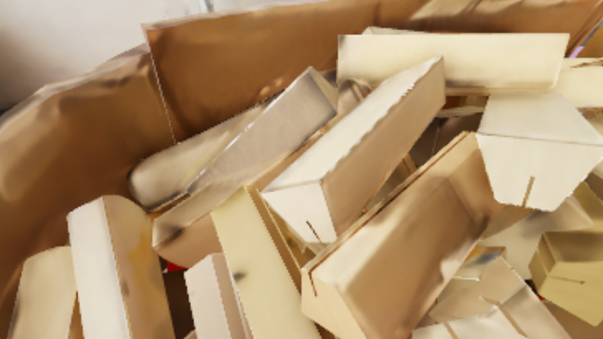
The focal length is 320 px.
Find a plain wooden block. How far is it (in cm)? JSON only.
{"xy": [365, 281], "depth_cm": 7.7}
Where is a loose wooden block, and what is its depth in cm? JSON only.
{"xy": [539, 164], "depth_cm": 9.0}
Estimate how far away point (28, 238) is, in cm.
15.7
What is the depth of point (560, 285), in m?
0.096
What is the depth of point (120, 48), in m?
1.329
